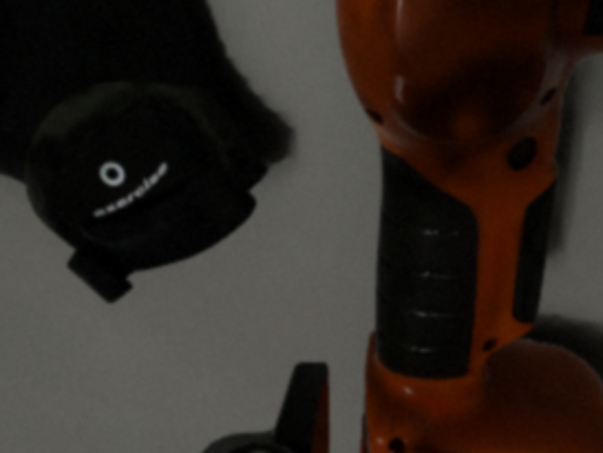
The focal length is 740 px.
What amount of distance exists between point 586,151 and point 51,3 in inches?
7.39

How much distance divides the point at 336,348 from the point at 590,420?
123mm

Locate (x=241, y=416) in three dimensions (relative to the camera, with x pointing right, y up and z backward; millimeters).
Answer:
(-32, -102, -390)

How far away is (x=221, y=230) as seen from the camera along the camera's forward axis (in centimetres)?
25.1

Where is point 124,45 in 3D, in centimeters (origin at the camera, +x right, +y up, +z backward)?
(-5.7, 5.9, -25.4)

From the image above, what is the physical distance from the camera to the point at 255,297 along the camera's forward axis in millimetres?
336

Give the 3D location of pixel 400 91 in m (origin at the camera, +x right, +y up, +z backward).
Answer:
(0.025, 0.033, -0.181)

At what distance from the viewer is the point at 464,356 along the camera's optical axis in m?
0.25

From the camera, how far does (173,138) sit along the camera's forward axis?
255 millimetres

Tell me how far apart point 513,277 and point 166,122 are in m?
0.13

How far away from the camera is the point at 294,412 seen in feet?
0.42

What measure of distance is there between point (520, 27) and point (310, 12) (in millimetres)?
100

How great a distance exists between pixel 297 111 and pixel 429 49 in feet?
0.35

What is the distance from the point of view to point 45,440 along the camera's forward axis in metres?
0.45

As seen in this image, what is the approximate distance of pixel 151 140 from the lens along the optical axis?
25.6 centimetres

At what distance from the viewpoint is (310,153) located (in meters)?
0.28

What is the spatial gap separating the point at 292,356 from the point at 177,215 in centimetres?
13.0

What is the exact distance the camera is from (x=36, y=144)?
280 mm
